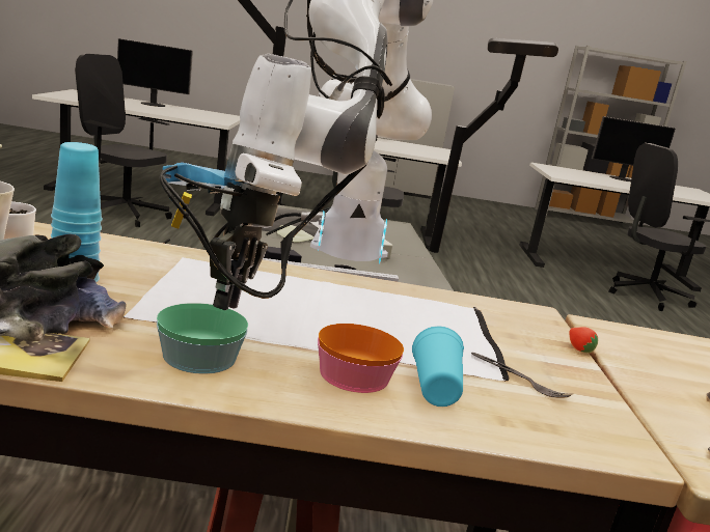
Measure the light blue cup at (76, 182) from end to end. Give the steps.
True span ≈ 12.7 cm
Edge pixels: (76, 142), (76, 225)
Span in the image = 225 − 142 = 83 px
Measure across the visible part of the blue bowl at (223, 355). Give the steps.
True span ≈ 10.1 cm
Edge pixels: (160, 345), (238, 352)
Span in the image = √((238 − 160)² + (352 − 345)²) = 78 px
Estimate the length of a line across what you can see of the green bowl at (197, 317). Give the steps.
True span ≈ 12.2 cm
Edge pixels: (157, 324), (248, 324)
Span in the image = 248 − 157 = 91 px
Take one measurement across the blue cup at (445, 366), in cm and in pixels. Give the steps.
True span ≈ 6.4 cm
Edge pixels: (416, 366), (462, 366)
Span in the image = 462 − 416 = 46 px
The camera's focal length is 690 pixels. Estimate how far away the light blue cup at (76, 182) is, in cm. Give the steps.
Depth = focal length × true span ÷ span in the image = 690 × 12.7 ÷ 83 = 105.6 cm
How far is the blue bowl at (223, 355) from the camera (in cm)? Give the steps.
Depth = focal length × true span ÷ span in the image = 690 × 10.1 ÷ 78 = 89.3 cm
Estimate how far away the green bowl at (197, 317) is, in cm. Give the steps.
Depth = focal length × true span ÷ span in the image = 690 × 12.2 ÷ 91 = 92.5 cm
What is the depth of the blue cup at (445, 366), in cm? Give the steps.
Depth = focal length × true span ÷ span in the image = 690 × 6.4 ÷ 46 = 96.0 cm
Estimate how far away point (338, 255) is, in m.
1.599
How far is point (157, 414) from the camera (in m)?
0.832
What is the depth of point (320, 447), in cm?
84.5
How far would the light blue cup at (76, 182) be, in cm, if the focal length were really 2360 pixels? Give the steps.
Depth = focal length × true span ÷ span in the image = 2360 × 12.7 ÷ 83 = 361.1 cm
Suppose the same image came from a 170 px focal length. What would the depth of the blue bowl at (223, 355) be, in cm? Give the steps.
Depth = focal length × true span ÷ span in the image = 170 × 10.1 ÷ 78 = 22.0 cm
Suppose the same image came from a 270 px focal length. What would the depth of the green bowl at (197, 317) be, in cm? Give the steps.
Depth = focal length × true span ÷ span in the image = 270 × 12.2 ÷ 91 = 36.2 cm
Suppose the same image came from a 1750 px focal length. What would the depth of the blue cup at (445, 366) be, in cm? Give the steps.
Depth = focal length × true span ÷ span in the image = 1750 × 6.4 ÷ 46 = 243.5 cm
